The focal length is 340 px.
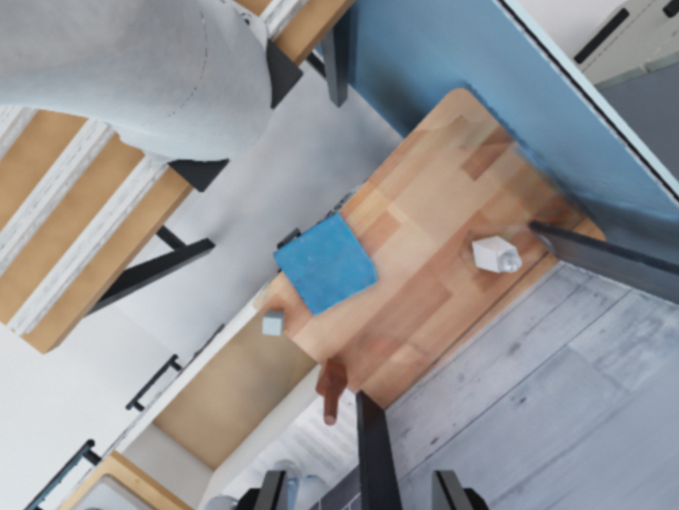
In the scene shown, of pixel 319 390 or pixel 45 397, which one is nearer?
pixel 319 390

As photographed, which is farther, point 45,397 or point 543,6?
point 45,397

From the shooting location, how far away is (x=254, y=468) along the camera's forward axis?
52.1 centimetres

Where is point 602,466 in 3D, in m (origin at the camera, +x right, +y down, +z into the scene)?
(0.188, 0.150, 0.247)

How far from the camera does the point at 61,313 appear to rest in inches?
17.41

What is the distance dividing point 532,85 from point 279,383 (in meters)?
0.558

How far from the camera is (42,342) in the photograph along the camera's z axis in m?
0.451

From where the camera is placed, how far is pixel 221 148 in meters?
0.338

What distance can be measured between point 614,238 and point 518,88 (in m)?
0.272

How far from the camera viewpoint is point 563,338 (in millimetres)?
353

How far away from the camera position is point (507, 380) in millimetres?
368

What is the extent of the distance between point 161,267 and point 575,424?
714 mm

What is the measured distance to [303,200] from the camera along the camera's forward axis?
96.2cm

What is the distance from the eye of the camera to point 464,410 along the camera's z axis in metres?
0.384

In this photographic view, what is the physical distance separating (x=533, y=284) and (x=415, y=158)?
9.06 inches

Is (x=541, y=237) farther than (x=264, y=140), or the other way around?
(x=264, y=140)

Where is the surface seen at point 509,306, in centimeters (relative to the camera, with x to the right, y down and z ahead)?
(22.9, 6.8, 45.8)
